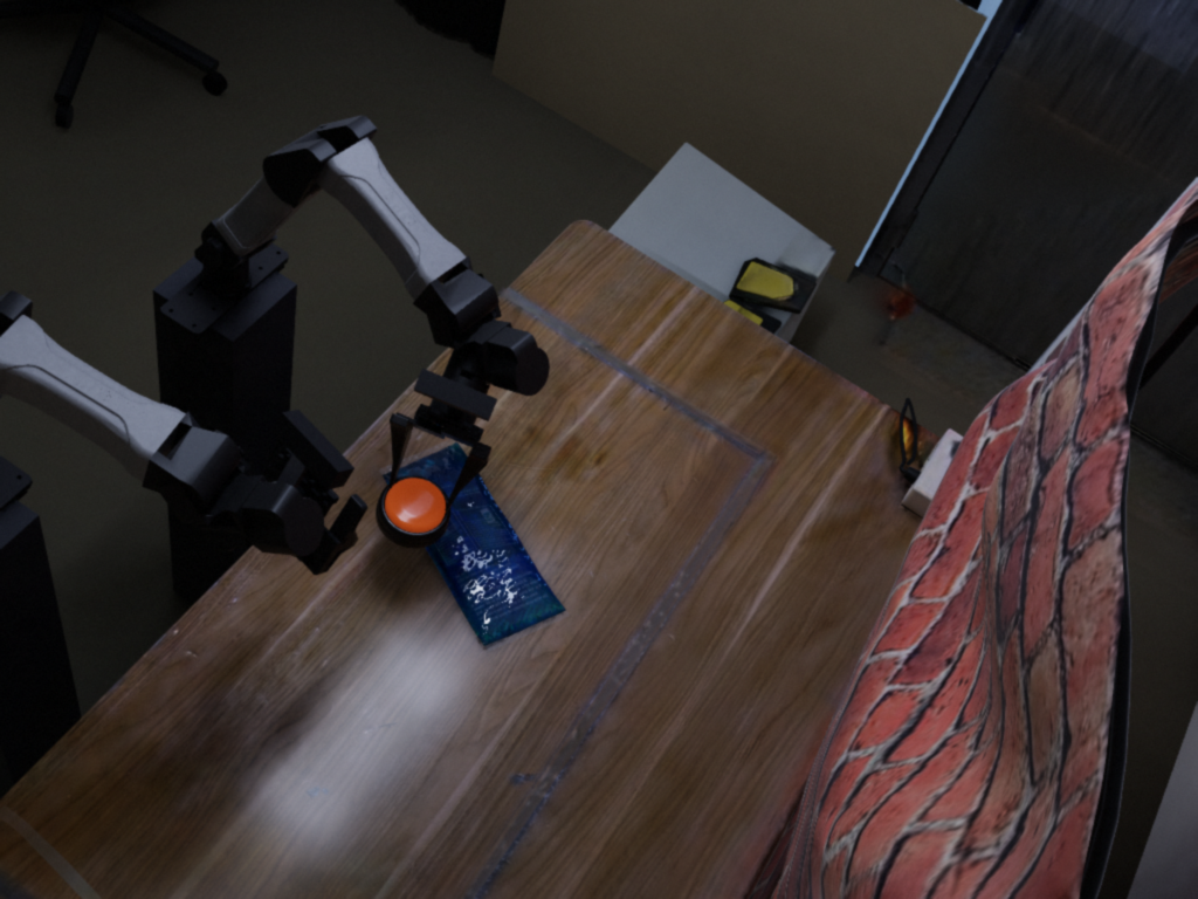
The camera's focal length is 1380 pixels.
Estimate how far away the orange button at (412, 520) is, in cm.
169.1
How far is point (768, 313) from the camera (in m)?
2.924
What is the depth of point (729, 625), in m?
1.814
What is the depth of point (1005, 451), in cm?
161.8
